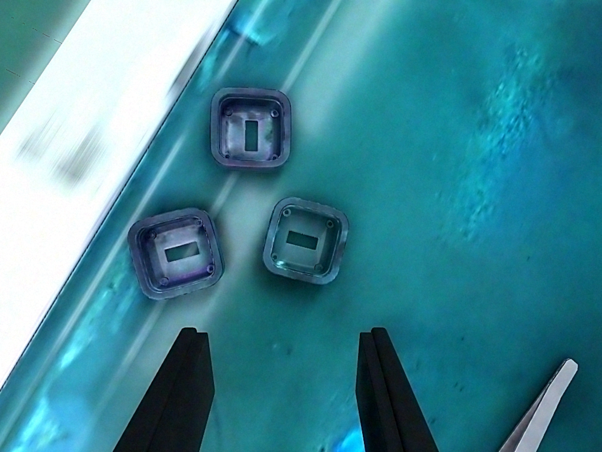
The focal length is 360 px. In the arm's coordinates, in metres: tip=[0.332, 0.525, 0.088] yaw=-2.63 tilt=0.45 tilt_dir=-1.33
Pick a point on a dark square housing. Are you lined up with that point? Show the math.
Dark square housing: at (323, 228)
Where the gripper would land: (274, 319)
Error right in the picture ≈ 0.021 m
Error up in the picture ≈ 0.039 m
Picture right, in the arm's axes = (cos(yaw), sin(yaw)) = (cos(-2.63), sin(-2.63)) = (-0.872, -0.490)
Picture up, in the arm's axes = (-sin(yaw), cos(yaw)) = (0.490, -0.872)
Move = error right × picture right + error up × picture up = 0.021 × (-0.872, -0.490) + 0.039 × (0.490, -0.872) = (0.001, -0.044) m
New position = tip + move = (0.332, 0.525) + (0.001, -0.044) = (0.333, 0.481) m
Length of the move = √(0.001² + (-0.044)²) = 0.044 m
Lined up (within 0.02 m)? 0.044 ≥ 0.02, so no
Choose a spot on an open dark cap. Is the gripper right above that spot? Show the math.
Open dark cap: at (225, 105)
Where the gripper would land: (274, 319)
Error right in the picture ≈ -0.020 m
Error up in the picture ≈ 0.088 m
Picture right, in the arm's axes = (cos(yaw), sin(yaw)) = (cos(-2.63), sin(-2.63)) = (-0.872, -0.490)
Picture up, in the arm's axes = (-sin(yaw), cos(yaw)) = (0.490, -0.872)
Move = error right × picture right + error up × picture up = -0.020 × (-0.872, -0.490) + 0.088 × (0.490, -0.872) = (0.061, -0.067) m
New position = tip + move = (0.332, 0.525) + (0.061, -0.067) = (0.393, 0.458) m
Length of the move = √(0.061² + (-0.067)²) = 0.091 m
Lined up (within 0.02 m)? 0.091 ≥ 0.02, so no
